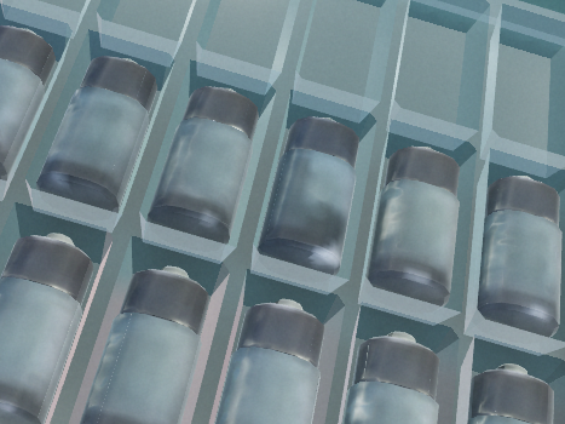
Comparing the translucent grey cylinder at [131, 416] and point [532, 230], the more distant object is point [532, 230].
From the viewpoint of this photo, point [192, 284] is 0.13 meters away.
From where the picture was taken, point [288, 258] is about 0.14 meters away.
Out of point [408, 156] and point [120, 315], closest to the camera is point [120, 315].
